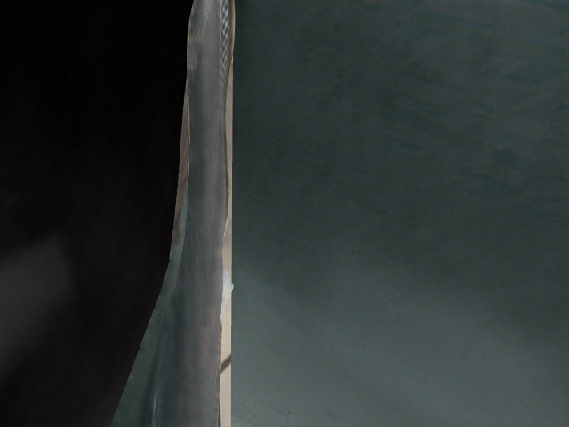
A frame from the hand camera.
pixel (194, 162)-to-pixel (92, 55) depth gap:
2.9 centimetres.
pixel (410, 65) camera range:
13.3 centimetres.
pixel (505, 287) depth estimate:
14.9 centimetres.
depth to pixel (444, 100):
13.2 centimetres.
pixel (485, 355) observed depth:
16.5 centimetres.
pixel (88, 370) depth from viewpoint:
17.0 centimetres.
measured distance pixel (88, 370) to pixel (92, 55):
9.9 centimetres.
